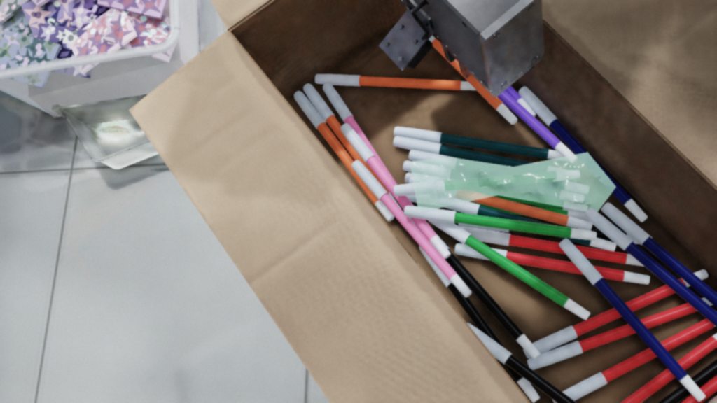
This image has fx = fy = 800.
Query: When you look at this picture and think about how far things are from the camera, which would you say is nearer, the spot at pixel x=95, y=186 or the red marker at x=601, y=379? Use a full sentence.
Result: Of the spot at pixel x=95, y=186 and the red marker at x=601, y=379, nearest the camera position is the red marker at x=601, y=379.
Query: The navy marker at x=613, y=215 further away than the spot at pixel x=113, y=199?
Result: Nope
Query: Range to the translucent green wrapper at x=433, y=180? Measure in centimetres. Use a full sentence.
Result: From where the picture was taken, the translucent green wrapper at x=433, y=180 is about 62.5 centimeters away.
Query: how far away is the black marker at x=498, y=313 from the camera in this shot
Measure in centimetres. Tell me briefly.
Result: The depth of the black marker at x=498, y=313 is 60.0 centimeters.
Query: Say whether the spot at pixel x=52, y=270 is located less than 200 centimeters from the camera that shot this.
Result: Yep
Query: How much farther from the viewer is the spot at pixel x=129, y=181 than the spot at pixel x=251, y=194? Measure in centimetres. Use a full sentence.
Result: The depth gap between the spot at pixel x=251, y=194 and the farther spot at pixel x=129, y=181 is 72.9 centimeters.
Query: What's the z-distance of the spot at pixel x=414, y=241 from the camera? Measure in centimetres. Use a full sentence.
Result: From where the picture was taken, the spot at pixel x=414, y=241 is about 64.6 centimeters away.
